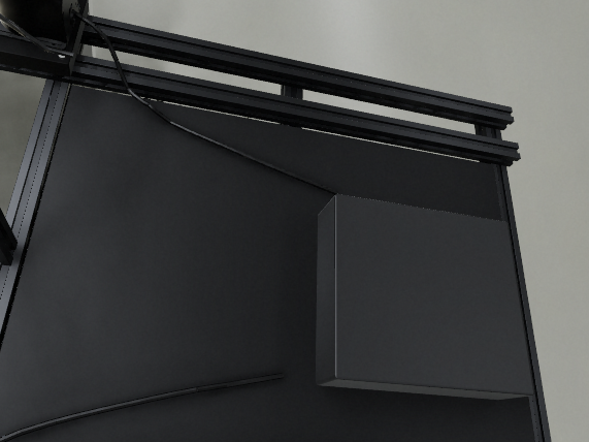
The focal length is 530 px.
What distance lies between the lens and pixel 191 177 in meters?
0.718

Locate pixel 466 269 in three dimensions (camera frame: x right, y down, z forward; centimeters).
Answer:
(22.5, 6.2, 70.6)

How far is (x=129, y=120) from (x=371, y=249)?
0.372 metres

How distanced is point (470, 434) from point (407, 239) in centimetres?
25.9

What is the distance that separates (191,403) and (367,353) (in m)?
0.209

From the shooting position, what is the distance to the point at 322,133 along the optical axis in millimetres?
808

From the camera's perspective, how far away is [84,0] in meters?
0.713

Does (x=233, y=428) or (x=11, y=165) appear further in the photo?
(x=11, y=165)

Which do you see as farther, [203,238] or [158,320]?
[203,238]

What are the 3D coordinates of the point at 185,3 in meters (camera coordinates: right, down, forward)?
(-0.370, -0.736, 1.756)

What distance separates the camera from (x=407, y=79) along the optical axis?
75.47 inches

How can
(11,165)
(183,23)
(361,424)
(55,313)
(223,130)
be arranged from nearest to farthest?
(55,313), (361,424), (223,130), (11,165), (183,23)

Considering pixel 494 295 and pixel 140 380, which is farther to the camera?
pixel 494 295

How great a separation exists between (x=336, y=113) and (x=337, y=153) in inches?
2.43

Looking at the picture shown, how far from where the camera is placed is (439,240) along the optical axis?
71.1cm

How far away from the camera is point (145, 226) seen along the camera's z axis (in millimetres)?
674

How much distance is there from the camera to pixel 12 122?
1.432m

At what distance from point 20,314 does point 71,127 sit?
0.819ft

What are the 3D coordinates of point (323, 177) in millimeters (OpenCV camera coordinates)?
(42, -65, 779)

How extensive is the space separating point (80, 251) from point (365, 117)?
452 mm

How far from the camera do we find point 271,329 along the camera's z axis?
0.672 m

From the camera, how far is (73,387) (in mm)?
585

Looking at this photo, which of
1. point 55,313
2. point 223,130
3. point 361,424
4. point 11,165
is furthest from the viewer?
point 11,165
